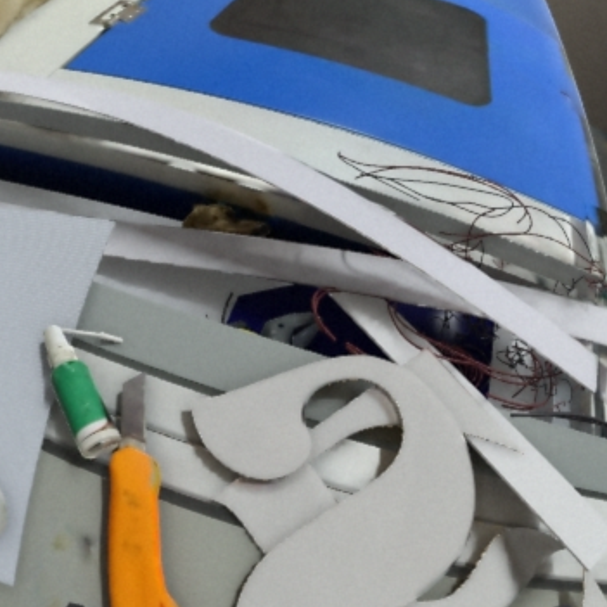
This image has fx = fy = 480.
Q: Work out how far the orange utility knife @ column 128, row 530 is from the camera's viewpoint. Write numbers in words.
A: Twenty-six centimetres.
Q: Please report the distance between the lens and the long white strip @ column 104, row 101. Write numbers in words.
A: Forty-six centimetres.
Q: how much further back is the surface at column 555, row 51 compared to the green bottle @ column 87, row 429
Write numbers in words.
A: Sixty-two centimetres.
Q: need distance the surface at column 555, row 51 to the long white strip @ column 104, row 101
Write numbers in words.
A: Ninety-nine centimetres.
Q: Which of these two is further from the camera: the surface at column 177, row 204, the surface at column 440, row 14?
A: The surface at column 440, row 14.
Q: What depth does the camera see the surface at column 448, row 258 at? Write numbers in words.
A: Forty-one centimetres.
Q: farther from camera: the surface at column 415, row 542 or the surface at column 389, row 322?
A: The surface at column 389, row 322.
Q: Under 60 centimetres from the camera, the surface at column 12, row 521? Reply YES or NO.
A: YES.
